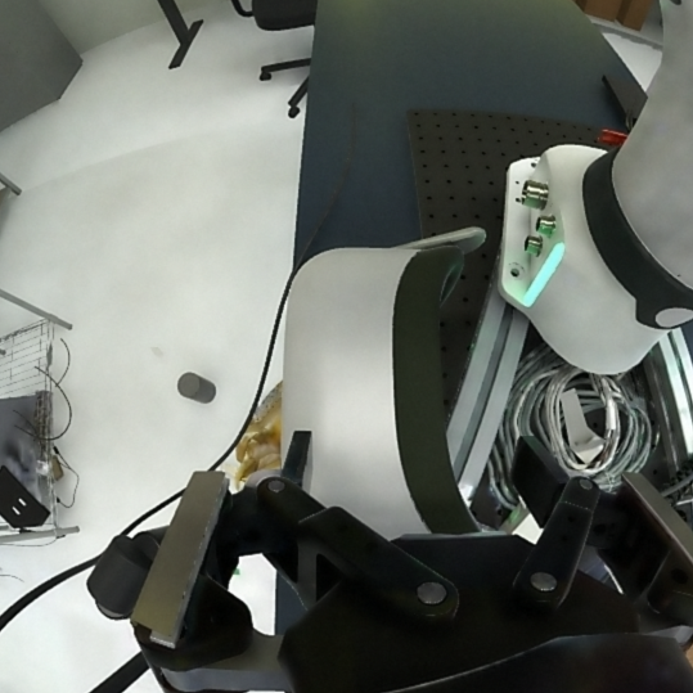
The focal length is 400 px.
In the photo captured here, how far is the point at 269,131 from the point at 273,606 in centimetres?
172.3

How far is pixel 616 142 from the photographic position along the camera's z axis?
213 millimetres

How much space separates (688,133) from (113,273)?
1.635 meters

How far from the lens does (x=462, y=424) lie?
300 millimetres

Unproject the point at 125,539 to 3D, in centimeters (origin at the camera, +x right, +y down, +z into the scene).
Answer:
(-10.7, 9.1, 15.5)

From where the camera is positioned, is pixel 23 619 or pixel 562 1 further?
pixel 23 619

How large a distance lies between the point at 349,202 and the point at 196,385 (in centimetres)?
79.1

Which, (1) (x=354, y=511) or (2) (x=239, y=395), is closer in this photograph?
(1) (x=354, y=511)

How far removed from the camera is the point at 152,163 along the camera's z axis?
59.30 inches

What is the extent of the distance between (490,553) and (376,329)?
0.136 m

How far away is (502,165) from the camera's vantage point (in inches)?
16.65

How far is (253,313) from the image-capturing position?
1230 mm

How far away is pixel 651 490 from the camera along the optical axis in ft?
0.315

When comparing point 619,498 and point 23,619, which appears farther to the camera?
point 23,619

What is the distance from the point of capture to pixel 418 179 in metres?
0.425

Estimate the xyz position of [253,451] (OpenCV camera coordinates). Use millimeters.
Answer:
(-233, 264, 957)

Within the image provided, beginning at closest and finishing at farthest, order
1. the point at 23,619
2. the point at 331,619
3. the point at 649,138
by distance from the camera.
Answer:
1. the point at 331,619
2. the point at 649,138
3. the point at 23,619

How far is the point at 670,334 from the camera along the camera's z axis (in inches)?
12.02

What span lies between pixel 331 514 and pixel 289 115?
1.720 meters

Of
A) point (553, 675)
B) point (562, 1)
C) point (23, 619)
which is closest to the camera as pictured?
point (553, 675)

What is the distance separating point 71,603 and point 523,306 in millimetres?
1653

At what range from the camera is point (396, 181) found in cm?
44.6

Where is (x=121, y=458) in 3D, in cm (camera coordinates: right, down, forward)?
(-74.7, 35.8, 113.4)
